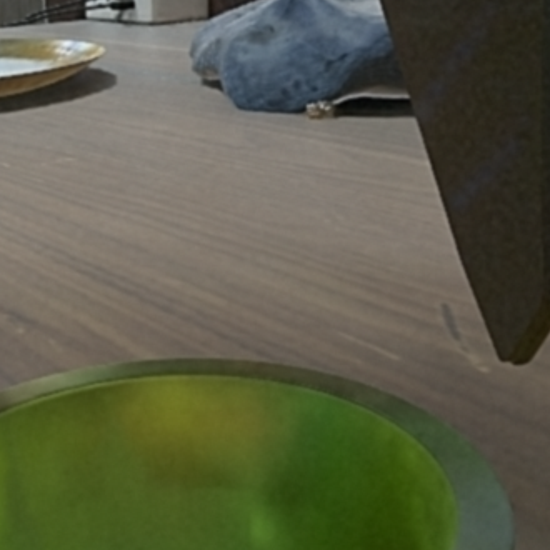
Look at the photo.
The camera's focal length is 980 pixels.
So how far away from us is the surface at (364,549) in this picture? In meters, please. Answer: around 0.098 m
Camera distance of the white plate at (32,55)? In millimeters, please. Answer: around 686 mm
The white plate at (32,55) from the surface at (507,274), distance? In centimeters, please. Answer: around 63.7 cm
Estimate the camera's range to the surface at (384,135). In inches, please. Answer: around 16.6 in
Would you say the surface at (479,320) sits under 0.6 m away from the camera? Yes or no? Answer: yes
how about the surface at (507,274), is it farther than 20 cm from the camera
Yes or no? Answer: no
